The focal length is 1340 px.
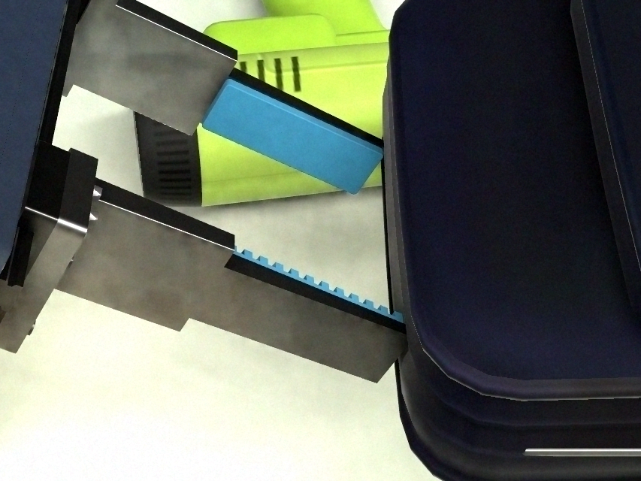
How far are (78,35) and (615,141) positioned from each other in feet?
0.454

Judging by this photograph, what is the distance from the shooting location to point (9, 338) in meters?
0.275

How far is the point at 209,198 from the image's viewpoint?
0.524 m

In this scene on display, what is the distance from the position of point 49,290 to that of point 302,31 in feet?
0.973

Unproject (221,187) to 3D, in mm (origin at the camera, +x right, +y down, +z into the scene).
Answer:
(-39, -21, 519)

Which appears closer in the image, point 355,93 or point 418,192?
point 418,192

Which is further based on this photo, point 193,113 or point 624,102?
point 193,113

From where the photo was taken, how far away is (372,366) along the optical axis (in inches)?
12.40

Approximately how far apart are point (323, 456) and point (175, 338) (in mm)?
77

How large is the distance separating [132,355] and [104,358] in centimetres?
1.1

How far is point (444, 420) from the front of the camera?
305 millimetres

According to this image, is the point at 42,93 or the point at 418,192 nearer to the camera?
the point at 42,93

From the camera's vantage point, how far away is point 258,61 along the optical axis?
522mm

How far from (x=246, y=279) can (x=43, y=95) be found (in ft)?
0.193

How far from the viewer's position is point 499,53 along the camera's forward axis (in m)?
0.347

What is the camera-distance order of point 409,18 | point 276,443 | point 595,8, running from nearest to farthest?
point 595,8
point 409,18
point 276,443

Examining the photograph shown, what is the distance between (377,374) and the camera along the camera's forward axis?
1.040 feet

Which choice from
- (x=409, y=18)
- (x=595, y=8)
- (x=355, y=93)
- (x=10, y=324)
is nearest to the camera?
(x=10, y=324)

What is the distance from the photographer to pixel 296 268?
531mm

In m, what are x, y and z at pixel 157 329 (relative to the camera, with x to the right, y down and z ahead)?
(-0.063, 0.034, 0.513)

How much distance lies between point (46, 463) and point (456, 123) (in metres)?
0.223

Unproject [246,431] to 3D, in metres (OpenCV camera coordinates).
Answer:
(-0.027, 0.069, 0.484)

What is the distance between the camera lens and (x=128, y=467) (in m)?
0.474
